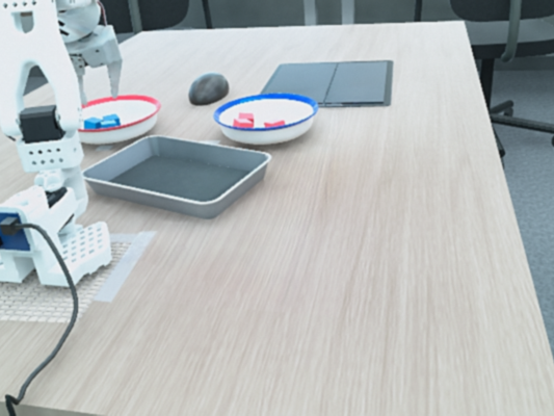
Q: depth check: the blue rimmed white dish at (x=262, y=106) vs the point at (x=493, y=154), which is farther
Return JSON.
A: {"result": "blue rimmed white dish at (x=262, y=106)"}
Q: depth check: the black rectangular panel at (x=350, y=79) vs the grey tray at (x=150, y=145), which is farther
Return JSON.
A: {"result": "black rectangular panel"}
Q: depth check: the point at (x=117, y=201) vs the mouse at (x=204, y=92), which is farther
Return JSON.
A: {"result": "mouse at (x=204, y=92)"}
Q: depth check: the point at (x=214, y=403) vs the point at (x=392, y=39), which is farther
Return JSON.
A: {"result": "point at (x=392, y=39)"}
Q: depth check: the point at (x=438, y=266) vs the point at (x=399, y=58), which is farther
Return JSON.
A: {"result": "point at (x=399, y=58)"}
